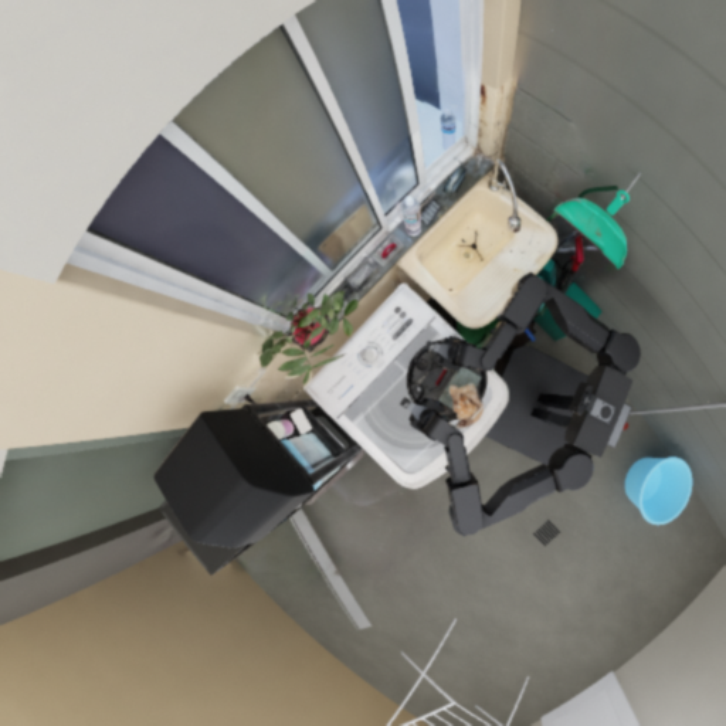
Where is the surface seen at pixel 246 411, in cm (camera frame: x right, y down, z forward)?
(-34.3, 14.3, 101.7)

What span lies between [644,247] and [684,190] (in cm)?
36.1

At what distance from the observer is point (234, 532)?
831 millimetres

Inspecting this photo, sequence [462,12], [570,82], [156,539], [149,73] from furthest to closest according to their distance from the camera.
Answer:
[156,539], [570,82], [462,12], [149,73]

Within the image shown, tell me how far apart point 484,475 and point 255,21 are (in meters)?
2.48

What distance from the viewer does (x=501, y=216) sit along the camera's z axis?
140.4 centimetres

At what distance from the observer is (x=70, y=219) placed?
1.135 ft

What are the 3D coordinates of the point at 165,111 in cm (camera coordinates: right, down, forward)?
(-25.7, -32.7, 34.1)

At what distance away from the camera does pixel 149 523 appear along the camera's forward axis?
1.51 meters

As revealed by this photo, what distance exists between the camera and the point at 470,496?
37.49 inches

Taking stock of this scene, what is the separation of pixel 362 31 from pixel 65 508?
1638mm

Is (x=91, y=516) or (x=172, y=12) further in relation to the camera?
(x=91, y=516)

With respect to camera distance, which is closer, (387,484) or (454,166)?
(454,166)

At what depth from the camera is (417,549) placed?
2312mm

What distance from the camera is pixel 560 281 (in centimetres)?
153.5

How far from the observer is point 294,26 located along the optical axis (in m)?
0.41

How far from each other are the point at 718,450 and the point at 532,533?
136.9 cm
